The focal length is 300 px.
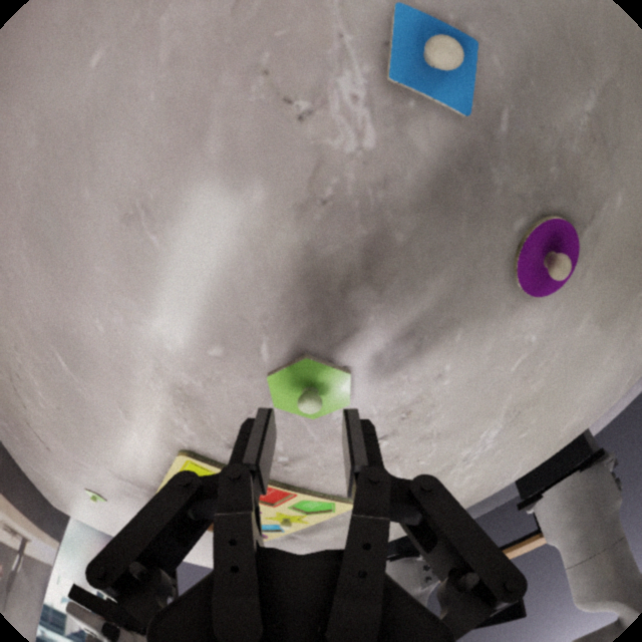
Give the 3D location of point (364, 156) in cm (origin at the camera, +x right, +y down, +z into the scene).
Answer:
(1.6, -5.8, 9.5)

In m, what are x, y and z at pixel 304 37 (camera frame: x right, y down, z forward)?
(-0.006, -0.096, 0.069)

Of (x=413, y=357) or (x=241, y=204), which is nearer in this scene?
(x=241, y=204)

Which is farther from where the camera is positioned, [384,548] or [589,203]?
[589,203]

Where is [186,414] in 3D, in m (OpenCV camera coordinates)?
(-0.090, 0.063, 0.179)

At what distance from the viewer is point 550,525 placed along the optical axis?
0.966ft

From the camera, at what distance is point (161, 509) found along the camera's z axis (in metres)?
0.08

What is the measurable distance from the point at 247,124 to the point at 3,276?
187 millimetres

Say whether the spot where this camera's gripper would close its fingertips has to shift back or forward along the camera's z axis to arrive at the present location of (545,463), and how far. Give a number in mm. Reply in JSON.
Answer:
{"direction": "forward", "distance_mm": 208}

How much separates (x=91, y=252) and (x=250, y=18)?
0.12 m

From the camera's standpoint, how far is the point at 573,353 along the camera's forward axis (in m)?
0.15

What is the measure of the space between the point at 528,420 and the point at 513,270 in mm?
152

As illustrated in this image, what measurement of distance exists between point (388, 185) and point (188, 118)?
0.258 feet

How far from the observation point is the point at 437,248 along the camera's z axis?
115mm

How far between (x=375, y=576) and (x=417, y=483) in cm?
4.1

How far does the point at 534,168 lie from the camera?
0.09 metres

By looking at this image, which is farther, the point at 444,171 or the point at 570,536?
the point at 570,536

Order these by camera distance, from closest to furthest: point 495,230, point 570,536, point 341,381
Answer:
1. point 495,230
2. point 341,381
3. point 570,536

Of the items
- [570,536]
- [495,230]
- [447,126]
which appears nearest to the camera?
[447,126]

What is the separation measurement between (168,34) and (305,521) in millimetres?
403

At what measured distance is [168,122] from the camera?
0.08 m

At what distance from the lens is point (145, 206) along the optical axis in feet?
0.34

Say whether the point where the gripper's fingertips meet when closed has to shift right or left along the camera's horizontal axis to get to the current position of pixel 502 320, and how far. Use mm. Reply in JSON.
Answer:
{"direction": "right", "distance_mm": 100}

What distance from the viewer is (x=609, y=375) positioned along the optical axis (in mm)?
171

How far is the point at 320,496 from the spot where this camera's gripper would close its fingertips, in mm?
156

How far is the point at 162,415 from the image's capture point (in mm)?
181

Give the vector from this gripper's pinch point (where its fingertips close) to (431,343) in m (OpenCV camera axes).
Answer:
(0.062, -0.041, 0.009)
